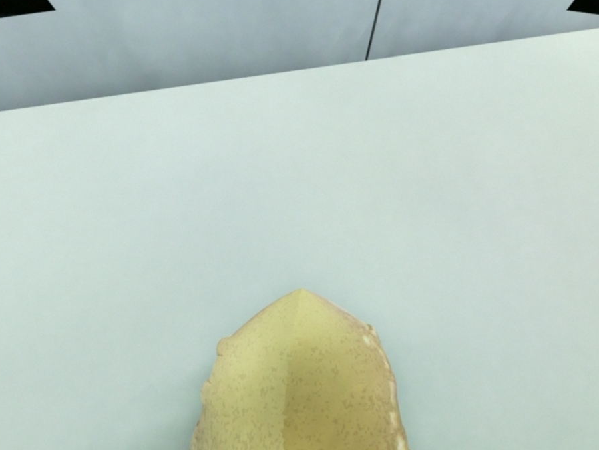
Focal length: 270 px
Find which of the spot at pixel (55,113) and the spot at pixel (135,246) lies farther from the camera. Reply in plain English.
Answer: The spot at pixel (55,113) lies farther out.
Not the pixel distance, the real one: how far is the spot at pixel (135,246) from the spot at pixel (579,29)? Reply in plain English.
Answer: Straight line: 0.580 m.
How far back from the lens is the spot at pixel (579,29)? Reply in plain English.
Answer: It's about 0.357 m away.
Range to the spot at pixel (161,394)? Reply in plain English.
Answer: Looks like 0.140 m.
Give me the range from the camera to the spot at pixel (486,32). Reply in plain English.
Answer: The spot at pixel (486,32) sits about 0.317 m away.
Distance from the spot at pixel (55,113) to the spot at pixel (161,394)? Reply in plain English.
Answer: About 0.248 m, straight-line.
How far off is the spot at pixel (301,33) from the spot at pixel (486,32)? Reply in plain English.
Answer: Estimated: 0.228 m.
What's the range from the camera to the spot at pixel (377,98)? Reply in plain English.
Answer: I'd estimate 0.269 m.
